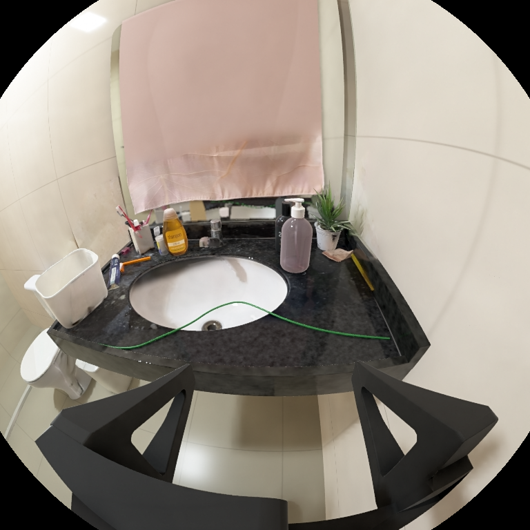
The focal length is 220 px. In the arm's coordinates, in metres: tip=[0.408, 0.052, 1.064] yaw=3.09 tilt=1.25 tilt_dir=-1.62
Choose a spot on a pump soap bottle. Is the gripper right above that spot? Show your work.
Pump soap bottle: pixel (289, 258)
Going straight down, the gripper lands at: (272, 470)
Error right in the picture: about 0.038 m
Error up in the picture: about 0.373 m
Picture right, in the arm's axes = (cos(yaw), sin(yaw)) = (cos(3.09), sin(3.09)) = (-0.999, 0.052)
Picture up, in the arm's axes = (-sin(yaw), cos(yaw)) = (-0.052, -0.999)
Move = error right * picture right + error up * picture up = 0.038 * (-0.999, 0.052) + 0.373 * (-0.052, -0.999) = (-0.057, -0.371) m
New position = tip + move = (0.408, 0.052) + (-0.057, -0.371) = (0.351, -0.319) m
Distance to move = sqrt((-0.057)^2 + (-0.371)^2) = 0.375 m
Lined up (within 0.02 m)? 0.375 >= 0.02, so no
